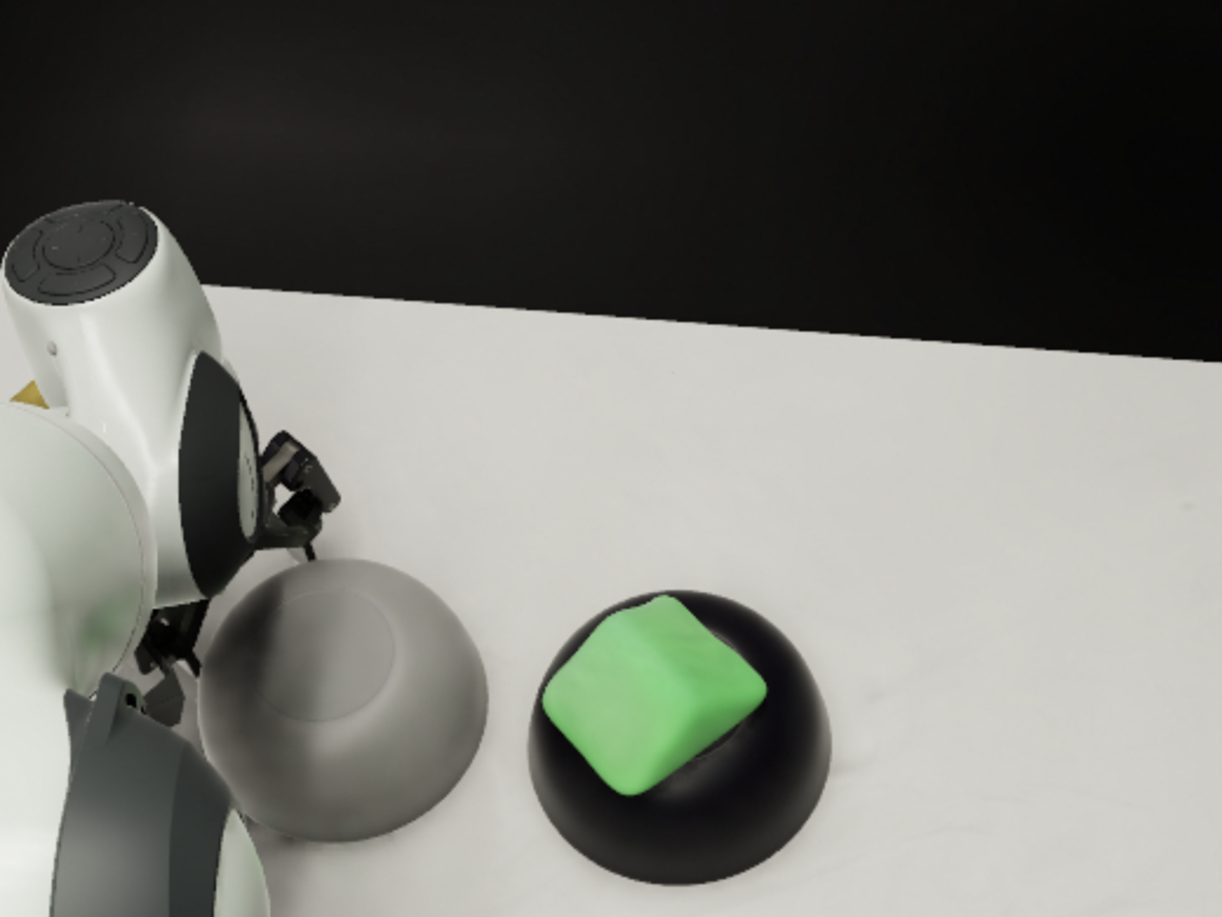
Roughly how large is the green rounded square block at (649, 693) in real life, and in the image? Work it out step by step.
True size: about 9.5 cm
Opposite edges: (585, 758), (710, 632)
Size in pixels = sqrt((710 - 585)^2 + (758 - 632)^2) = 177 px
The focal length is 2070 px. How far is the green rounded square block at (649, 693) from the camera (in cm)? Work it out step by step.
Depth = focal length * true size / size in pixels = 2070 * 9.5 / 177 = 111.1 cm
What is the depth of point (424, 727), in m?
1.125
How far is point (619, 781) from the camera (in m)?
1.067
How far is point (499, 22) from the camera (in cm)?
239.6
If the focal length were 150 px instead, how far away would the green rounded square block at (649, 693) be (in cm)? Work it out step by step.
Depth = focal length * true size / size in pixels = 150 * 9.5 / 177 = 8.1 cm
